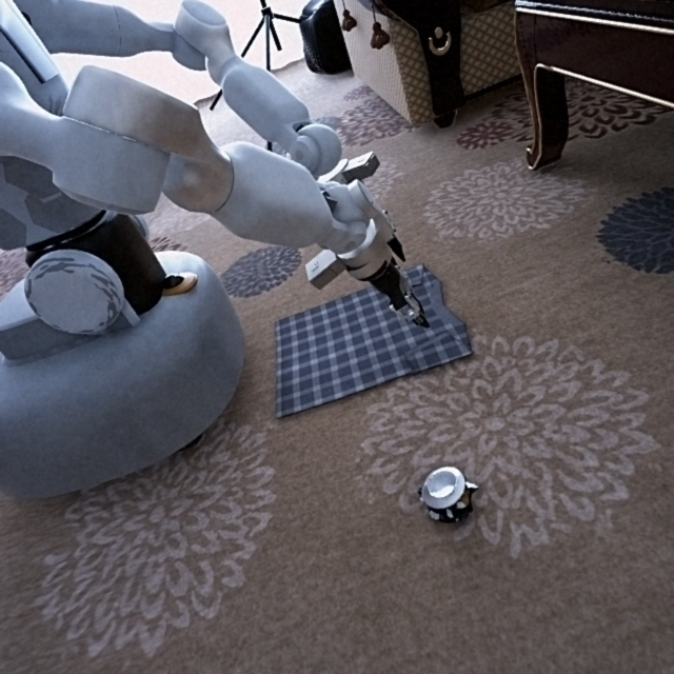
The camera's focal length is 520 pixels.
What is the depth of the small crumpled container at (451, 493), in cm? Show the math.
Real size: about 7.1 cm
Edges: (426, 479), (469, 513)
Size in the image = sqrt((469 - 426)^2 + (513 - 479)^2) = 55 px
Distance from the camera = focal length * real size / size in the image = 520 * 7.1 / 55 = 67.1 cm
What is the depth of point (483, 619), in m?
0.615
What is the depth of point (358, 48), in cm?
222.8
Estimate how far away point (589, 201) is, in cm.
119.8
